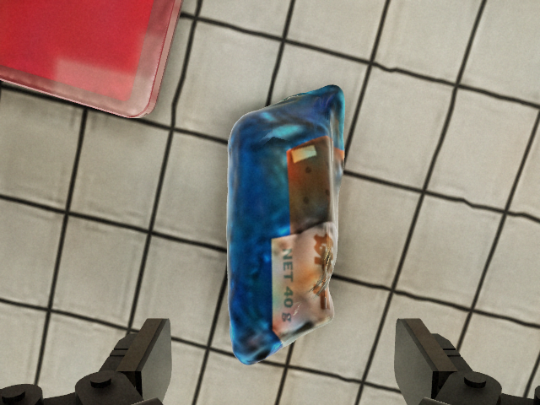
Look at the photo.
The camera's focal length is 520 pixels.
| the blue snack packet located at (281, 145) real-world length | 4.0 in |
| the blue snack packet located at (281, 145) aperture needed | 1.7 in |
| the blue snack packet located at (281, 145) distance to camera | 7.3 in |
